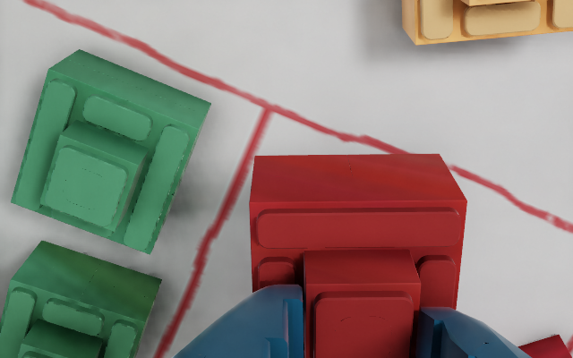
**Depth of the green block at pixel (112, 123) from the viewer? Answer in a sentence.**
Seen from the camera, the green block at pixel (112, 123) lies at a depth of 13.4 cm.

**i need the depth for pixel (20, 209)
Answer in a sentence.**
Pixel (20, 209) has a depth from the camera of 16.6 cm.

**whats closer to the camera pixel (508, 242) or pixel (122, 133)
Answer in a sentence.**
Of pixel (508, 242) and pixel (122, 133), nearest the camera position is pixel (122, 133).

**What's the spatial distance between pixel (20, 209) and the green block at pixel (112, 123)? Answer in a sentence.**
The Euclidean distance from pixel (20, 209) to the green block at pixel (112, 123) measures 4.9 cm.

